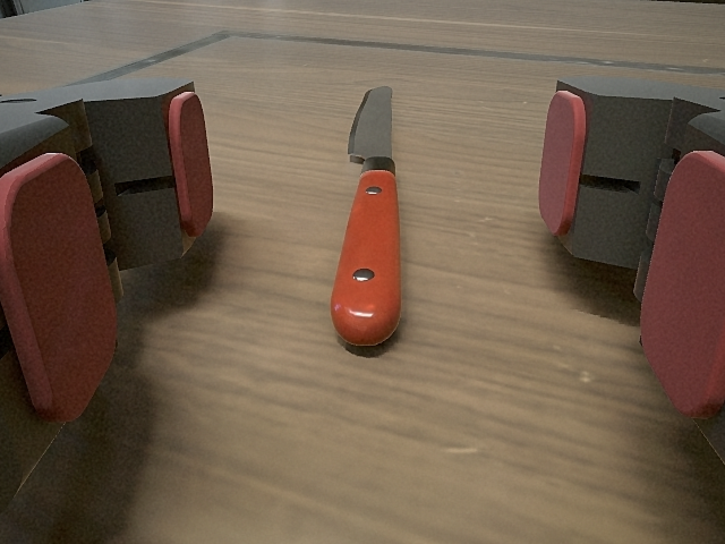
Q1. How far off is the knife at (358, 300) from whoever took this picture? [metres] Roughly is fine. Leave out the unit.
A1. 0.13

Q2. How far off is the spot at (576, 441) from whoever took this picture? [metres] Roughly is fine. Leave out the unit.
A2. 0.11

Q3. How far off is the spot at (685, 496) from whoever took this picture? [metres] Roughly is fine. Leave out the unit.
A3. 0.10

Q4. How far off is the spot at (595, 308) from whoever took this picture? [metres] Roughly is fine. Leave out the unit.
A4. 0.15

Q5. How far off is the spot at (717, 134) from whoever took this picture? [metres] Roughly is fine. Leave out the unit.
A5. 0.08

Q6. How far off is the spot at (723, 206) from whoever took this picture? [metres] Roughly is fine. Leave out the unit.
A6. 0.07

